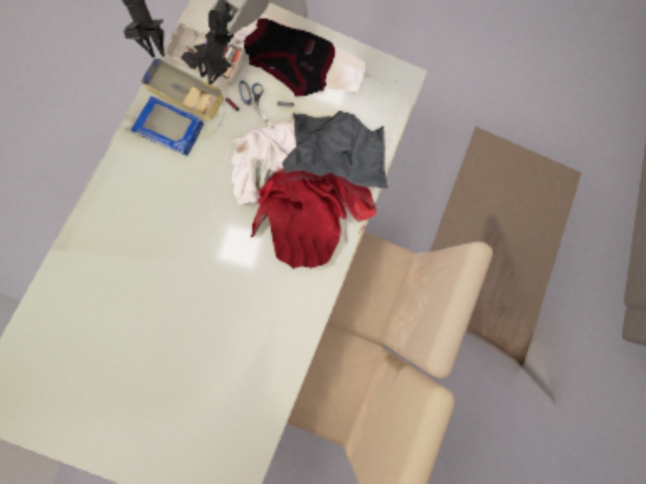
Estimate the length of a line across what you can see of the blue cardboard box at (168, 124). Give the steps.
True size ~ 14.3 cm
Edges: (159, 144), (176, 107)
Apparent size = sqrt((176 - 159)**2 + (144 - 107)**2) = 41 px
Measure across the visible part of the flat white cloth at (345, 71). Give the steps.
True size ~ 13.1 cm
Edges: (330, 67), (363, 77)
Apparent size = sqrt((363 - 330)**2 + (77 - 67)**2) = 34 px
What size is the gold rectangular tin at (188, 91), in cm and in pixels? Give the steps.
True size ~ 28.0 cm
Edges: (146, 71), (219, 107)
Apparent size = sqrt((219 - 146)**2 + (107 - 71)**2) = 81 px
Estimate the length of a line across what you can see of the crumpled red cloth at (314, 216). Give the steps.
True size ~ 33.1 cm
Edges: (304, 266), (323, 174)
Apparent size = sqrt((323 - 304)**2 + (266 - 174)**2) = 94 px
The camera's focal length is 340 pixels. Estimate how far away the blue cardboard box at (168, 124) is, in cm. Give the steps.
Depth = focal length * true size / apparent size = 340 * 14.3 / 41 = 118.6 cm
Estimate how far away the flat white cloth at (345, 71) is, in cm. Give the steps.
Depth = focal length * true size / apparent size = 340 * 13.1 / 34 = 131.0 cm
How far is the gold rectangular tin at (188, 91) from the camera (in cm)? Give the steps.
Depth = focal length * true size / apparent size = 340 * 28.0 / 81 = 117.5 cm
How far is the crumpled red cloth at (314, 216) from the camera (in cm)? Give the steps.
Depth = focal length * true size / apparent size = 340 * 33.1 / 94 = 119.7 cm
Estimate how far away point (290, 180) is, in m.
1.18
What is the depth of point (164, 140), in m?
1.19
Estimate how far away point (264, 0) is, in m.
1.03
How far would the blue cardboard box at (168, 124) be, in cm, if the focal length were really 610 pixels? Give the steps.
Depth = focal length * true size / apparent size = 610 * 14.3 / 41 = 212.8 cm
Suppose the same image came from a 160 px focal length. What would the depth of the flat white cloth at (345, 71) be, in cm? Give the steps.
Depth = focal length * true size / apparent size = 160 * 13.1 / 34 = 61.6 cm
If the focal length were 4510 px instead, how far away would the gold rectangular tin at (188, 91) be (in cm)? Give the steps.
Depth = focal length * true size / apparent size = 4510 * 28.0 / 81 = 1559.0 cm
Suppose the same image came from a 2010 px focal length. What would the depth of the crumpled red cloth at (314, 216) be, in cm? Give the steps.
Depth = focal length * true size / apparent size = 2010 * 33.1 / 94 = 707.8 cm
